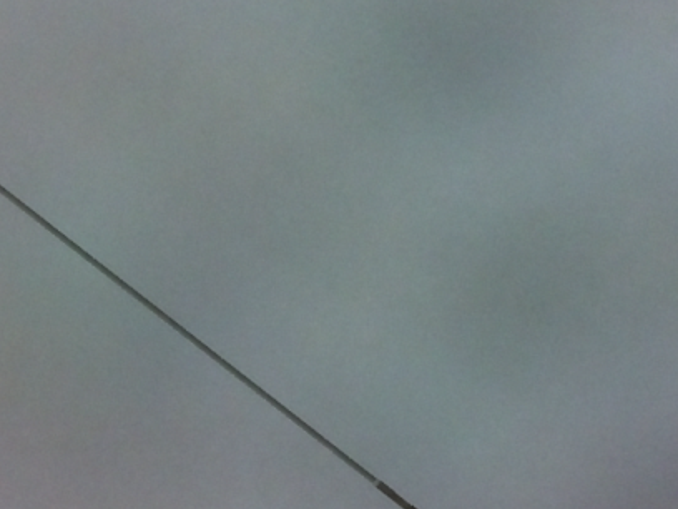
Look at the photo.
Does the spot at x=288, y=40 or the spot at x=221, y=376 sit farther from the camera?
spot at x=221, y=376

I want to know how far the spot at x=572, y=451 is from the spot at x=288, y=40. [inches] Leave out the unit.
9.3

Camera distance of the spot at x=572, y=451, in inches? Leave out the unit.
16.1

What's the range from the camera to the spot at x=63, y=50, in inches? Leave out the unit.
15.7

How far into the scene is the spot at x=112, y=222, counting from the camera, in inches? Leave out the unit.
16.7

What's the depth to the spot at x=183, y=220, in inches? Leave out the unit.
16.3

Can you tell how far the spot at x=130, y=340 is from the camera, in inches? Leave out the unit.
17.5

